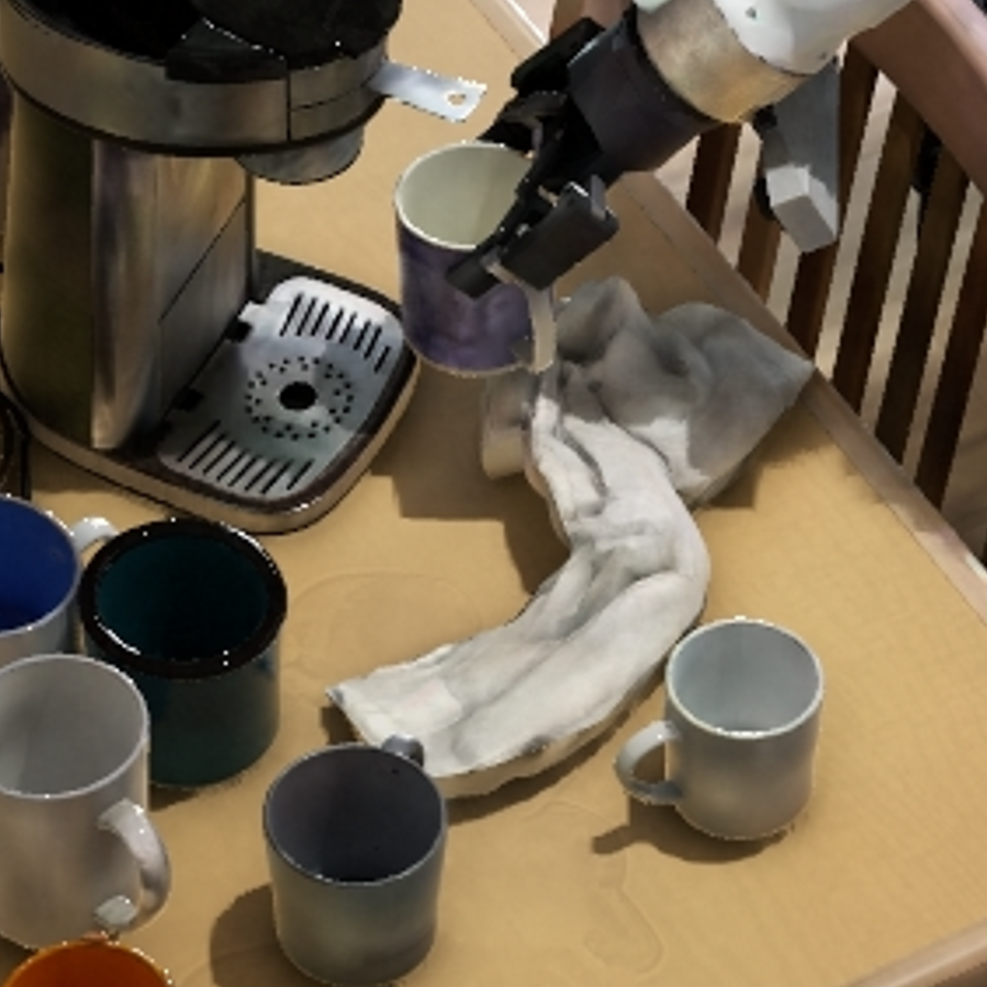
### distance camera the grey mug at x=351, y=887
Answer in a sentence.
I'd estimate 11.0 feet.

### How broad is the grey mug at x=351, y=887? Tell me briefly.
roughly 0.3 feet

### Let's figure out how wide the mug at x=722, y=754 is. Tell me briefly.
Somewhere near 0.3 feet.

